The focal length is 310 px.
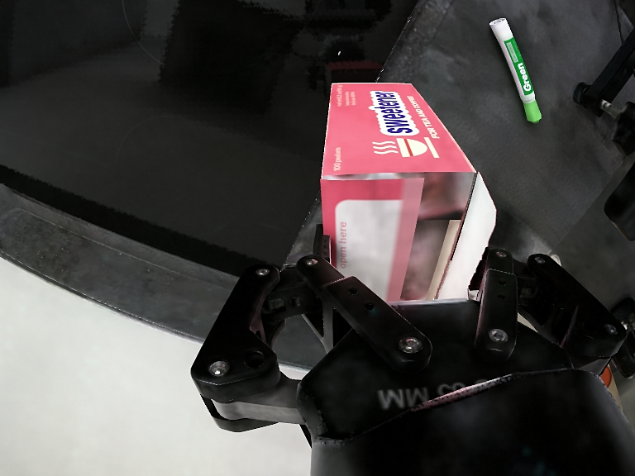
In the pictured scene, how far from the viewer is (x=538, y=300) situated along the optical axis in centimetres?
11.6

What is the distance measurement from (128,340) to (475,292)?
53.1 cm

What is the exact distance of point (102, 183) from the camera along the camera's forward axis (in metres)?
0.34

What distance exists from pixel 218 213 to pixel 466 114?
12.30 inches

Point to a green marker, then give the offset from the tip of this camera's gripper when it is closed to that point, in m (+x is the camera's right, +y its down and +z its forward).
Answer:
(513, 58), offset (0.152, -0.174, 0.052)

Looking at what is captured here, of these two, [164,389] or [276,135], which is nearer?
[276,135]

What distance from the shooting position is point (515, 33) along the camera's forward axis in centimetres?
21.7

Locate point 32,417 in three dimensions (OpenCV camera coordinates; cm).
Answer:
(-35.4, 22.3, 21.4)

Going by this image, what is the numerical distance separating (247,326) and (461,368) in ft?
0.20

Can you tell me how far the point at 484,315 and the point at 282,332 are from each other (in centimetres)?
40.9

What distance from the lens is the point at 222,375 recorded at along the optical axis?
7.0cm

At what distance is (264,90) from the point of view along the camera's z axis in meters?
0.27

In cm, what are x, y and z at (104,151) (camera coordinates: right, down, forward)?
(-26.8, -10.9, 31.1)

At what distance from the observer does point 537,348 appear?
0.231ft

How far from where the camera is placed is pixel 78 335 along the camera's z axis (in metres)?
0.33

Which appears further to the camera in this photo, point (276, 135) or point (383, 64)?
point (276, 135)

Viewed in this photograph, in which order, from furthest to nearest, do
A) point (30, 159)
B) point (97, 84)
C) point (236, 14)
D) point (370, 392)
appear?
point (30, 159) → point (97, 84) → point (236, 14) → point (370, 392)

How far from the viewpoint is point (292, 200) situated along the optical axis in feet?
1.16
